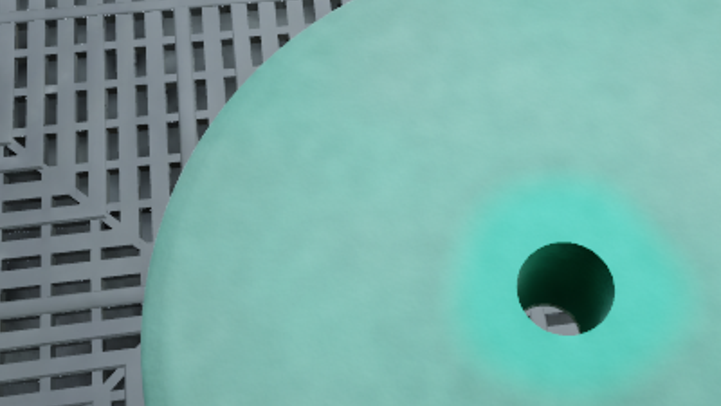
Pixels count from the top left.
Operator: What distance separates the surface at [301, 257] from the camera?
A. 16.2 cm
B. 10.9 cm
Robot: B. 10.9 cm
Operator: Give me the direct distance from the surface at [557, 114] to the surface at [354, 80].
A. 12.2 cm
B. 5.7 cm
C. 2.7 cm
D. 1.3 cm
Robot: C. 2.7 cm
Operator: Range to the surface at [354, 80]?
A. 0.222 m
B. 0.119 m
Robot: B. 0.119 m
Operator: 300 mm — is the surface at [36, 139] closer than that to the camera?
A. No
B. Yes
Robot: A. No
